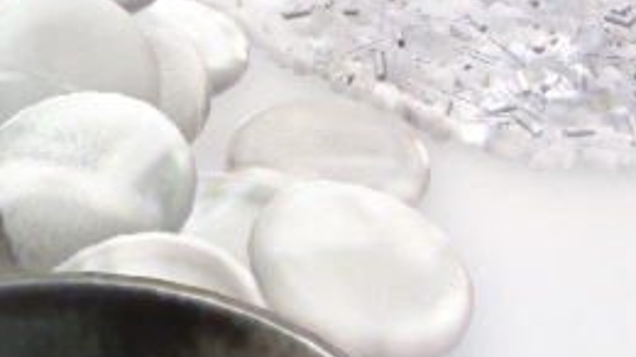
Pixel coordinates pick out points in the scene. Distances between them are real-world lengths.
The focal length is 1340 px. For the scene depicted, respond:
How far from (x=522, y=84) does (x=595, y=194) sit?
36mm

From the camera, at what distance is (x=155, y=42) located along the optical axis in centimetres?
30.5

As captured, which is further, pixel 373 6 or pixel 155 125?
pixel 373 6

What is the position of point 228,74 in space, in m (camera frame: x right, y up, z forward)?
(-0.021, 0.025, 0.321)

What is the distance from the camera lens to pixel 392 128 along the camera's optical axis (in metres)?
0.30

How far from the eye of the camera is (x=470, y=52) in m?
0.34

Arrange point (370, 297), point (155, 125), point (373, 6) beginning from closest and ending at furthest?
point (370, 297) < point (155, 125) < point (373, 6)

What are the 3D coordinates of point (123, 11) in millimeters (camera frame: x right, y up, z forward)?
(-42, 36, 287)

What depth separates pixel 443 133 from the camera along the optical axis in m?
0.31

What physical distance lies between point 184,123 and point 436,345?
0.275 ft

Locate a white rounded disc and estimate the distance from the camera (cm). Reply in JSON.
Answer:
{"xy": [59, 172], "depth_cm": 25.9}

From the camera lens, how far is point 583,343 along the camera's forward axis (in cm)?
26.1

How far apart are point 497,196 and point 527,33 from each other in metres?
0.07

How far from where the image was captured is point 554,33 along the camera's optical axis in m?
0.35

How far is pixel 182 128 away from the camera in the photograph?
0.30 meters

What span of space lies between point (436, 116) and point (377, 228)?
60 millimetres

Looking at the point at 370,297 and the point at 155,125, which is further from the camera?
the point at 155,125

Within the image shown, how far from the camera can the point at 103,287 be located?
0.505 ft
